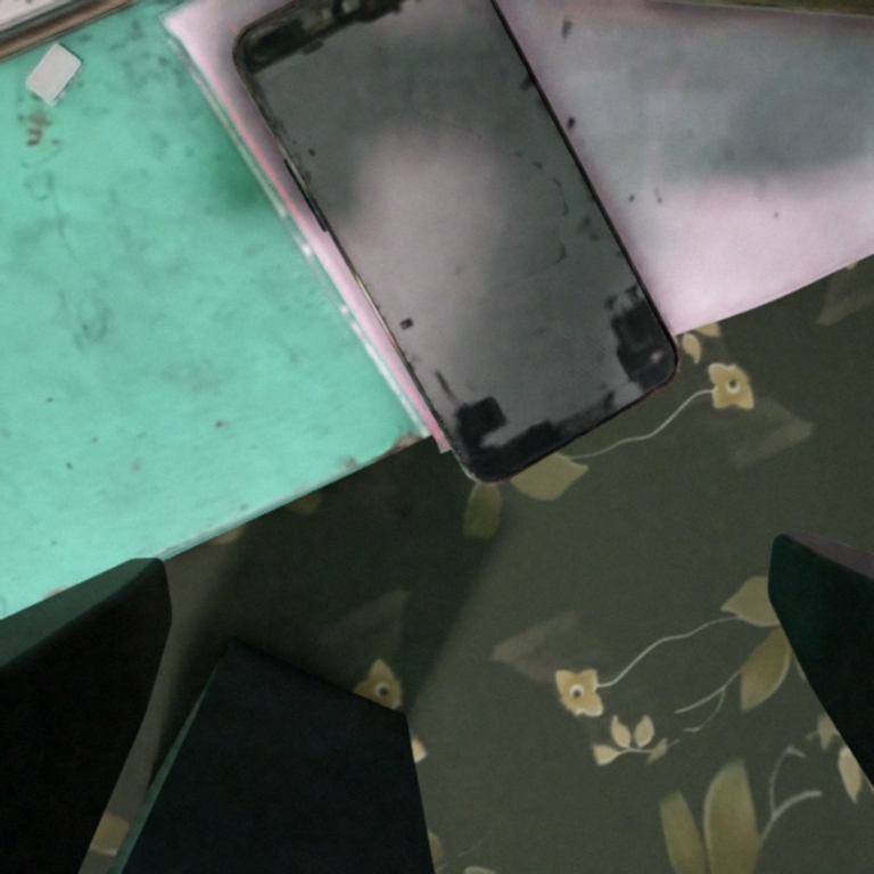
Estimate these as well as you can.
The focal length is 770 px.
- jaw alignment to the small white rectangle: Left 10.9 cm; up 8.5 cm
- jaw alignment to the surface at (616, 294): Right 5.5 cm; up 2.0 cm
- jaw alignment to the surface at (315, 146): Left 3.6 cm; up 6.3 cm
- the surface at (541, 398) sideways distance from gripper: Right 3.1 cm
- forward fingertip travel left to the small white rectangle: 15.2 cm
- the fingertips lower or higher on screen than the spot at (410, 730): Higher
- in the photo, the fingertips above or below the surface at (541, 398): Below
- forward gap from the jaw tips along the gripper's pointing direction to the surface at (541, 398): 13.1 cm
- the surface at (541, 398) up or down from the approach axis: Down
